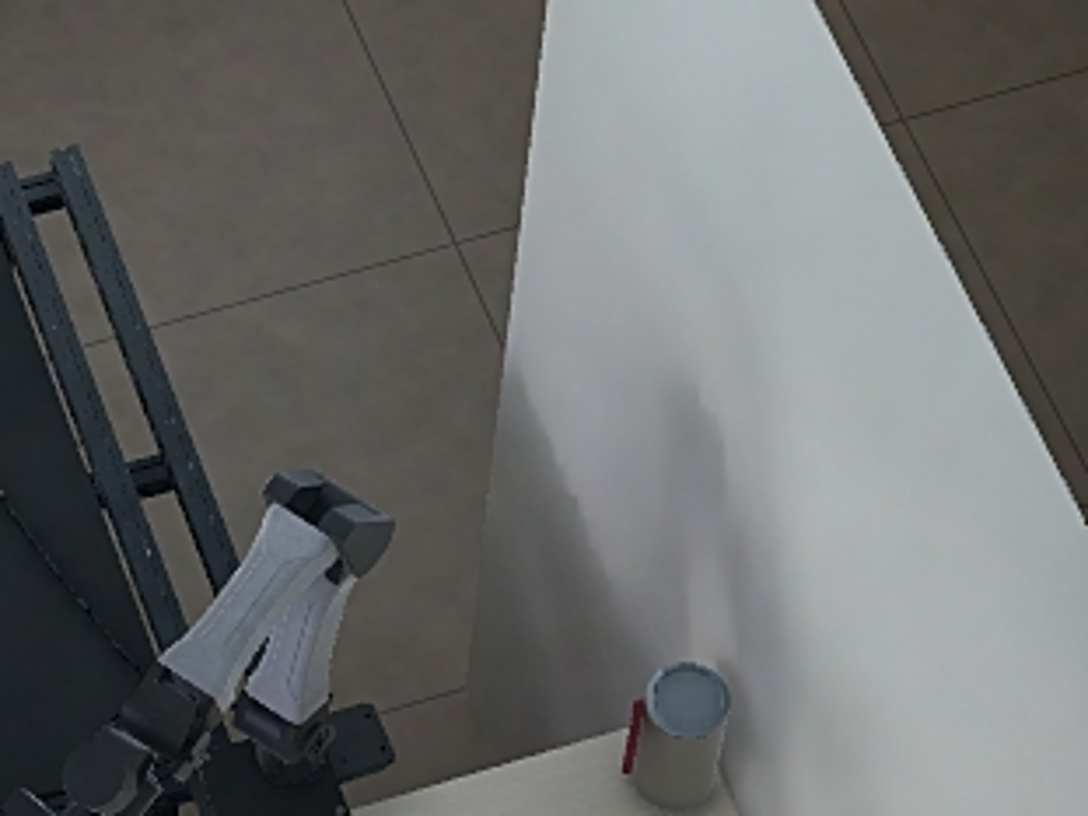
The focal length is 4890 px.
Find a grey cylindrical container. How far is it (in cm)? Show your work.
Pixel: (680, 716)
Opposite edges: (630, 726), (720, 744)
Span in the image = √((720 - 630)² + (744 - 726)²) = 92 px
Physical span ≈ 9.3 cm
Distance from the camera = focal length × physical span / span in the image = 4890 × 9.3 / 92 = 494.3 cm
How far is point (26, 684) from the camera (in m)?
4.795
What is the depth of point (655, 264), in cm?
451.9
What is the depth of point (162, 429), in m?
4.912
